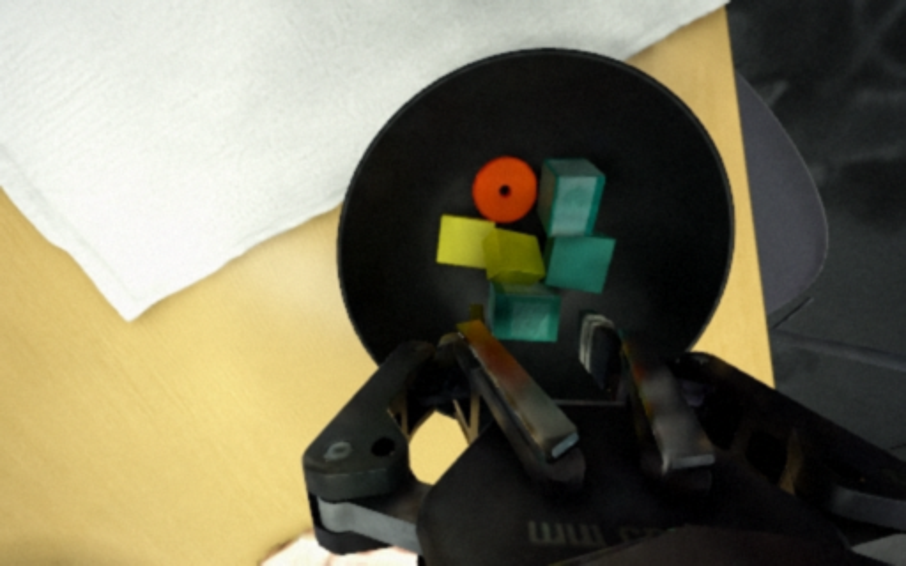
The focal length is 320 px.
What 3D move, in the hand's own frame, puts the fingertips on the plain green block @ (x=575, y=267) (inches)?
It's 1.1 in right, 1.0 in up and 0.7 in forward in the gripper's frame.
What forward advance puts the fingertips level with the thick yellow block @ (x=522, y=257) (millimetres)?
18 mm more.
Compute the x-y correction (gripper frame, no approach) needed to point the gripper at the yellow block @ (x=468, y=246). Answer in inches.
Aligning the claw with the yellow block @ (x=468, y=246) in the tool frame takes 1.3 in left and 1.3 in up.
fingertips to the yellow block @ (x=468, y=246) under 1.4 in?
No.
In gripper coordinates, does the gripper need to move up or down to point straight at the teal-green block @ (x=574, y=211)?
For pointing at the teal-green block @ (x=574, y=211), the required vertical shift in gripper coordinates is up.
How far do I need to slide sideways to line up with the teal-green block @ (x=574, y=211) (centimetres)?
Close to 1.9 cm right.
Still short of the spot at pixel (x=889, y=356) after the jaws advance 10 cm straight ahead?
Yes.
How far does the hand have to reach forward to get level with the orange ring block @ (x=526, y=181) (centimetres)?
It's 3.4 cm.
